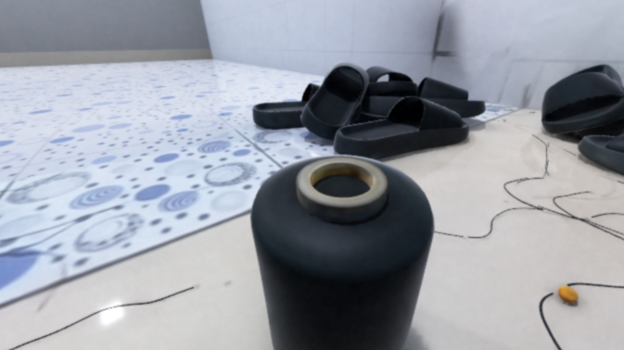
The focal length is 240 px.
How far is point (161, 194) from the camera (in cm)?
27.4
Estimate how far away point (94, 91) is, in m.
0.930
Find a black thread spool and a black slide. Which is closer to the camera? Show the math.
Black thread spool: pixel (362, 250), depth ≈ 7.4 cm
Black slide: pixel (327, 106), depth ≈ 42.7 cm
Depths: 7.4 < 42.7
Answer: black thread spool
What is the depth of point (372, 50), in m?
0.960
